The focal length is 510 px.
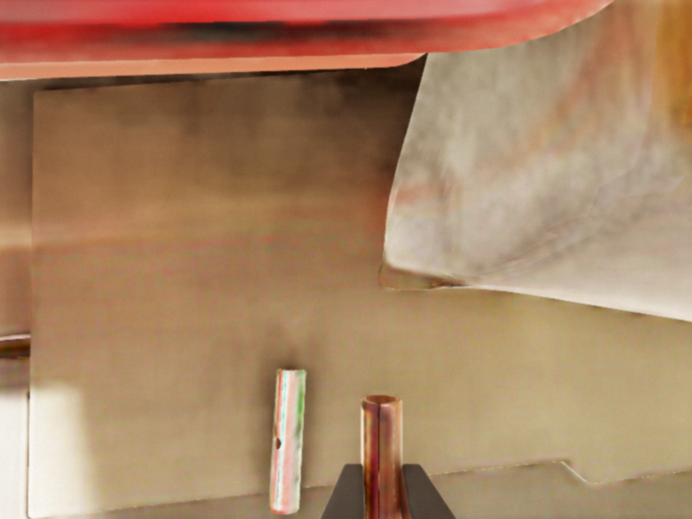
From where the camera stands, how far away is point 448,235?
0.462ft

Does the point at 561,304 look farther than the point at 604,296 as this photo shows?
Yes

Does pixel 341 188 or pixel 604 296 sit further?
pixel 341 188

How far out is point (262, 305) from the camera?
0.565ft

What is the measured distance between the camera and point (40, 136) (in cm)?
17.3

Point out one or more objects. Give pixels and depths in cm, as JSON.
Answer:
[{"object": "loose metal sleeve", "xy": [292, 401], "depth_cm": 15.8}]

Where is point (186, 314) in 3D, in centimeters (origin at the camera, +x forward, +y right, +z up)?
(16.9, -5.3, -1.8)

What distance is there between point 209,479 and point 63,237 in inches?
3.66

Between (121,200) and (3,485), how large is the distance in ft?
0.317

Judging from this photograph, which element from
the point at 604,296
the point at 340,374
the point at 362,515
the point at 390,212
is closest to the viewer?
the point at 362,515

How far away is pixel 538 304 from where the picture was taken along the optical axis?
0.602 feet

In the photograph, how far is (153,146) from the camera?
0.177 meters

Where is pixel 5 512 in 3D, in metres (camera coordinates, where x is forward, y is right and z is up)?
(0.157, -0.106, -0.078)

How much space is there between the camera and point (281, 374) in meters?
0.161

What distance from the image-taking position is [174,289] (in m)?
0.170

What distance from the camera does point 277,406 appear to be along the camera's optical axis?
0.160m

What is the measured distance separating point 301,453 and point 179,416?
4.1cm

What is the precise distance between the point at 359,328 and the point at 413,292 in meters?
0.023
